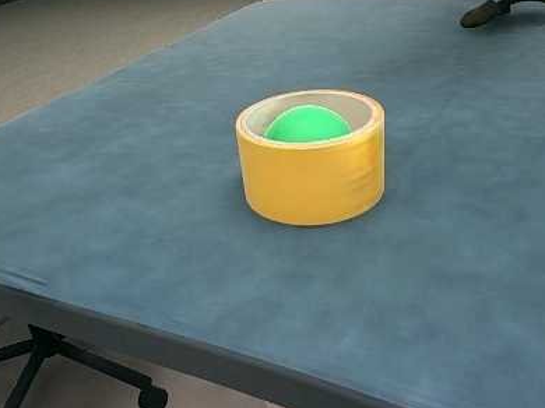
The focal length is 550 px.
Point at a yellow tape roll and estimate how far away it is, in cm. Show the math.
Pixel: (357, 182)
Edges: (240, 157), (384, 157)
Size in pixels = 384 − 240 = 144 px
True size ≈ 8.5 cm
Depth = focal length × true size / size in pixels = 550 × 8.5 / 144 = 32.5 cm
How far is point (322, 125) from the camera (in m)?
0.32
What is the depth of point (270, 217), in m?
0.33
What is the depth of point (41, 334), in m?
1.18
